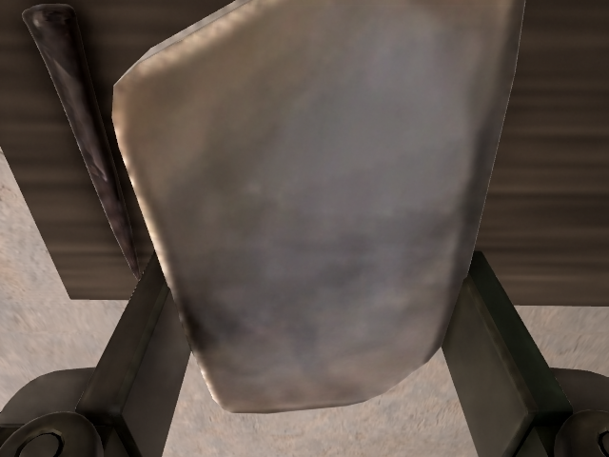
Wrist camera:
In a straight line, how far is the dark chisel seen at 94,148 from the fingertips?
8.8 centimeters.
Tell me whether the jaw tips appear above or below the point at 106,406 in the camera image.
Above.
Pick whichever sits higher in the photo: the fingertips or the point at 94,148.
The point at 94,148.
